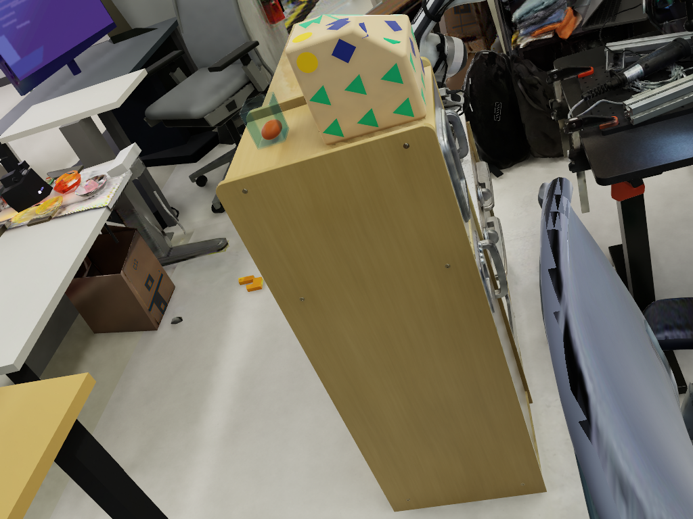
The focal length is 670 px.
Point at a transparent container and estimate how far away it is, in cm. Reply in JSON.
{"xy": [258, 121], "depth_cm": 119.5}
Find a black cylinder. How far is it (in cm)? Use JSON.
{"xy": [673, 51], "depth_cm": 146.7}
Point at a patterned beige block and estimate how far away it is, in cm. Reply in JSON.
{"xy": [329, 56], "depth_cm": 103.9}
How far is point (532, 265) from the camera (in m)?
2.25
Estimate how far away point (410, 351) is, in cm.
134.7
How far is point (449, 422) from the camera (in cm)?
147.5
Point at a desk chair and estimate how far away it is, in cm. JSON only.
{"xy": [227, 71], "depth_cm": 326.3}
